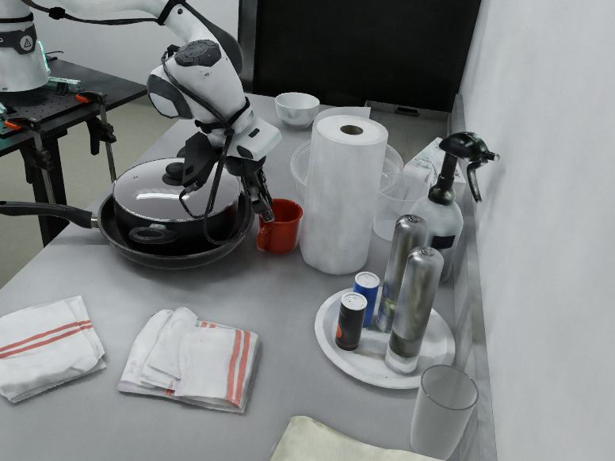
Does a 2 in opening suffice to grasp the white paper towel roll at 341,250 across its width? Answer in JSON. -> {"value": false}
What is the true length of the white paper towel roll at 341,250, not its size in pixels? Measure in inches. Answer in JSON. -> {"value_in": 13}
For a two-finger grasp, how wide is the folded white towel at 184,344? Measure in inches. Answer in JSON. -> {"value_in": 8}
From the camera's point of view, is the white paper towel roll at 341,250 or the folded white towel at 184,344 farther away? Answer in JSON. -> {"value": "white paper towel roll"}
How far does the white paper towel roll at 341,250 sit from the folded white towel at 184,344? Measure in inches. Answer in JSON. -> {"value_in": 14}
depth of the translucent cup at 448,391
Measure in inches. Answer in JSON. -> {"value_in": 30}
